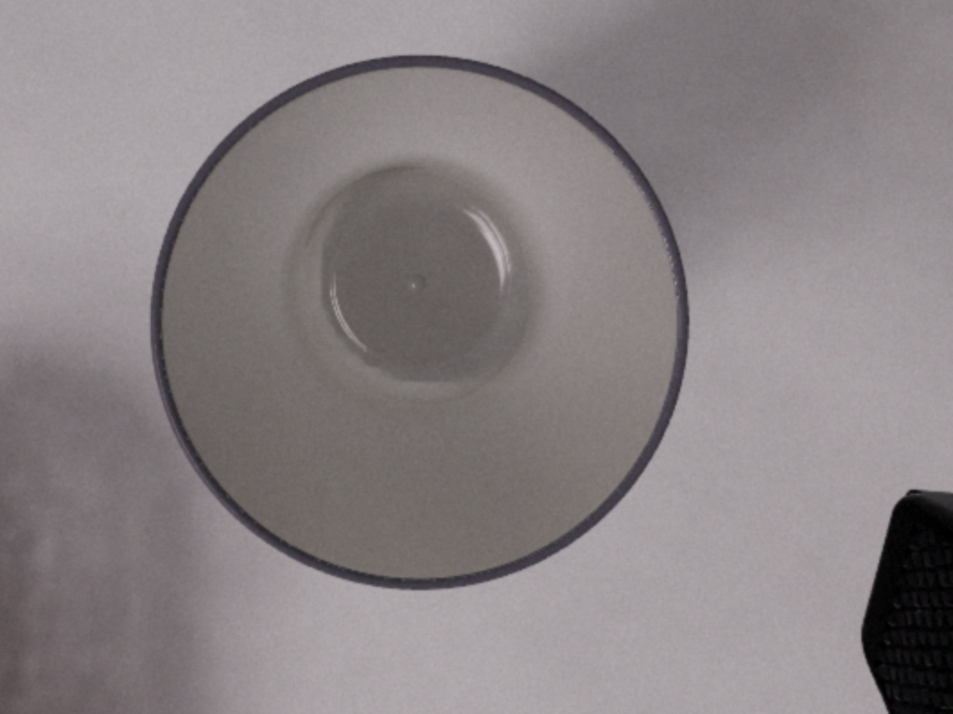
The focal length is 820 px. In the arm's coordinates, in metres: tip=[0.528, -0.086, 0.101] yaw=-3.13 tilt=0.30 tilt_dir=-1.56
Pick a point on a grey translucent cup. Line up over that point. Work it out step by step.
Grey translucent cup: pixel (404, 239)
Spot straight below the gripper: (400, 372)
Offset right in the picture ≈ 0.001 m
Offset up in the picture ≈ 0.032 m
Picture right, in the arm's axes = (cos(yaw), sin(yaw)) = (cos(-3.13), sin(-3.13)) = (-1.000, -0.012)
Picture up, in the arm's axes = (-sin(yaw), cos(yaw)) = (0.012, -1.000)
Move = offset right * picture right + offset up * picture up = 0.001 * (-1.000, -0.012) + 0.032 * (0.012, -1.000) = (-0.001, -0.032) m
Target = tip + move = (0.528, -0.086) + (-0.001, -0.032) = (0.527, -0.118) m
Distance to move = sqrt((-0.001)^2 + (-0.032)^2) = 0.032 m
Lined up to begin with (within 0.02 m)? 0.032 >= 0.02, so no
